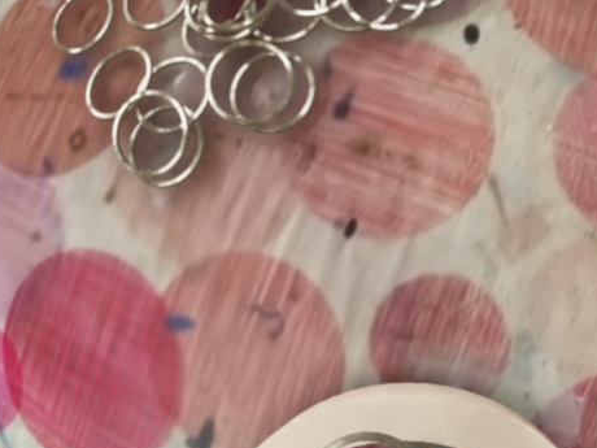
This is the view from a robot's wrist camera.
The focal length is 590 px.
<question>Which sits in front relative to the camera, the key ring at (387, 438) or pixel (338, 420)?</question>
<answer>The key ring at (387, 438)</answer>
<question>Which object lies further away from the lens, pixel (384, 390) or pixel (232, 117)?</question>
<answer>Pixel (232, 117)</answer>
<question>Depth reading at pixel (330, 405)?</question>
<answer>Roughly 13.1 cm</answer>
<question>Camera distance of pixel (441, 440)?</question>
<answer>Roughly 12.3 cm</answer>
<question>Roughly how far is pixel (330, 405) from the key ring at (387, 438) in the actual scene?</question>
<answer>Roughly 2.8 cm</answer>
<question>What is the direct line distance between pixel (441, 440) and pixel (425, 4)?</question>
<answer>Roughly 11.3 cm</answer>
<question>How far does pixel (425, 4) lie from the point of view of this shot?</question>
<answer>Roughly 15.2 cm</answer>
